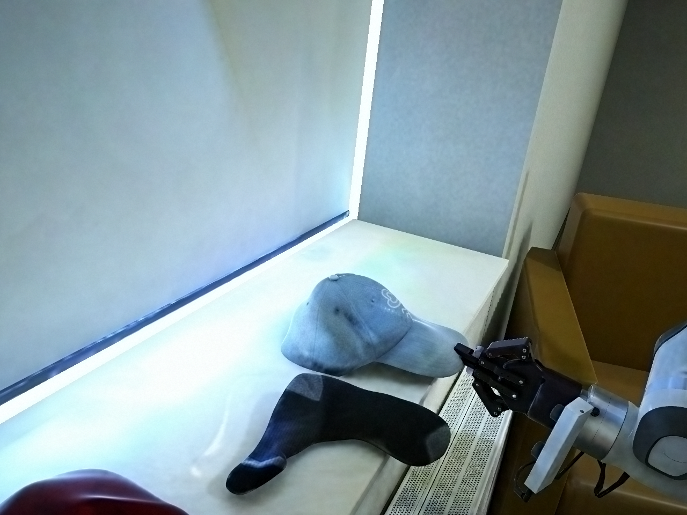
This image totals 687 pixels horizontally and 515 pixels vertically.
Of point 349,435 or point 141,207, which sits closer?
point 349,435

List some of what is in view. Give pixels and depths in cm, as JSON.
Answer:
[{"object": "light blue cap", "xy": [330, 330], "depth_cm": 78.5}, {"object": "dark sock", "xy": [306, 418], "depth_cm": 67.3}]

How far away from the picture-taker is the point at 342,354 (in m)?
0.784

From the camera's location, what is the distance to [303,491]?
59.8 cm

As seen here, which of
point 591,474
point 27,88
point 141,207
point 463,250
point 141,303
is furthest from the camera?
point 463,250

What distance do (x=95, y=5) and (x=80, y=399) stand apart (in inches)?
18.31

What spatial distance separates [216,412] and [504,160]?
843mm

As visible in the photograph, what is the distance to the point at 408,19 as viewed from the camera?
4.009 ft

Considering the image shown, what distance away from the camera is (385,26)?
4.099 feet

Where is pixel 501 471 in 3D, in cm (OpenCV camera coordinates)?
(36.6, 49.7, 128.4)

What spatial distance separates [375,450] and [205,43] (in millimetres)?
582

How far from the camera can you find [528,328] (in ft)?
4.235

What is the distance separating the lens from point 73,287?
2.214 ft

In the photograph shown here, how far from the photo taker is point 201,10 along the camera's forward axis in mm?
739

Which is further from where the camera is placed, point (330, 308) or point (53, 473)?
point (330, 308)

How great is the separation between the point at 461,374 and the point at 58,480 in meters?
0.835

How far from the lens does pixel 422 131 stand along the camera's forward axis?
1287mm

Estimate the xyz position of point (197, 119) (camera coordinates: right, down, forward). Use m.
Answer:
(-0.208, -0.196, 0.788)
